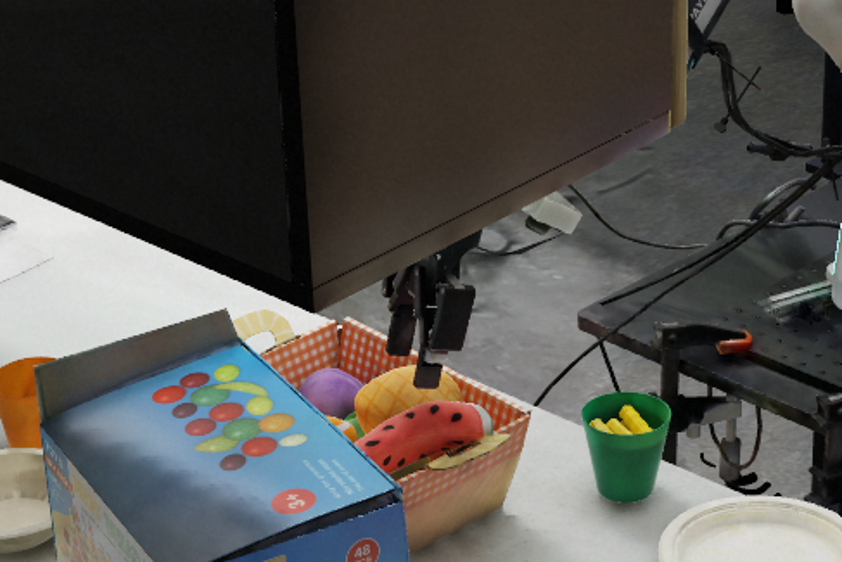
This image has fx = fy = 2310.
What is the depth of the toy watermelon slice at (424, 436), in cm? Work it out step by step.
Real span ≈ 4.7 cm
Opposite edges: (413, 406), (432, 456)
Span in the image = √((432 - 413)² + (456 - 406)²) = 53 px
Distance from the camera = focal length × real span / span in the image = 2310 × 4.7 / 53 = 204.8 cm
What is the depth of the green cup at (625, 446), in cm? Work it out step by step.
Real span ≈ 10.2 cm
Opposite edges: (625, 392), (625, 503)
Span in the image = 503 - 392 = 111 px
Distance from the camera = focal length × real span / span in the image = 2310 × 10.2 / 111 = 212.3 cm
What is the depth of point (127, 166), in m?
1.46
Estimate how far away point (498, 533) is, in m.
2.06
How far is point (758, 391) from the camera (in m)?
2.39
